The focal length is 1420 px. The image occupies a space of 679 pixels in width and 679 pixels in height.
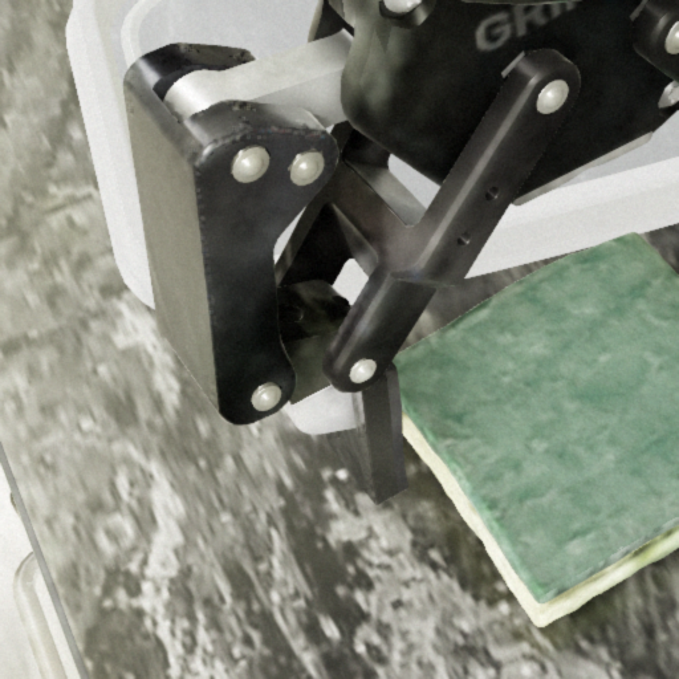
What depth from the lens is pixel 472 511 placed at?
0.316 meters

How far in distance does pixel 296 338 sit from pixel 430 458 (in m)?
0.094

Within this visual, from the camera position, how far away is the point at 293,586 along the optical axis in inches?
12.75

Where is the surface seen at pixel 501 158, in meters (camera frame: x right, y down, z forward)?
(0.026, -0.029, 0.225)

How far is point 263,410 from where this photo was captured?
0.237 m

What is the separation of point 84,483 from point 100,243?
0.244 feet

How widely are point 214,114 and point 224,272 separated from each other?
0.025 meters

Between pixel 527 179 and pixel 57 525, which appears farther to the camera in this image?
pixel 57 525

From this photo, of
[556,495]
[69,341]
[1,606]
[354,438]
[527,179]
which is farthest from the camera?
[1,606]

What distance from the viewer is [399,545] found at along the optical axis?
1.075 feet

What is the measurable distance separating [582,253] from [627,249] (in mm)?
11

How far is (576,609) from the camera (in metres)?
0.313

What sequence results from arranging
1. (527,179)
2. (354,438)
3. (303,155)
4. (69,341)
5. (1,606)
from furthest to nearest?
(1,606), (69,341), (354,438), (527,179), (303,155)

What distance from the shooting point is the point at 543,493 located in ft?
1.020

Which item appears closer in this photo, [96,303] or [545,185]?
[545,185]

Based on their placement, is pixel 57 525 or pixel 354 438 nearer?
pixel 354 438

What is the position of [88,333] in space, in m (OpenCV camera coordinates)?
(-0.065, -0.002, 0.369)

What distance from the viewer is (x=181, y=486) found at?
34.1 centimetres

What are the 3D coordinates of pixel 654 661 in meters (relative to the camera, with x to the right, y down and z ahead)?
(0.068, 0.069, 0.307)

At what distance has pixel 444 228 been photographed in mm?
229

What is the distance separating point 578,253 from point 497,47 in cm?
13.5

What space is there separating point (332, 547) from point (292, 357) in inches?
3.77

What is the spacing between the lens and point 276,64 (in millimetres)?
216
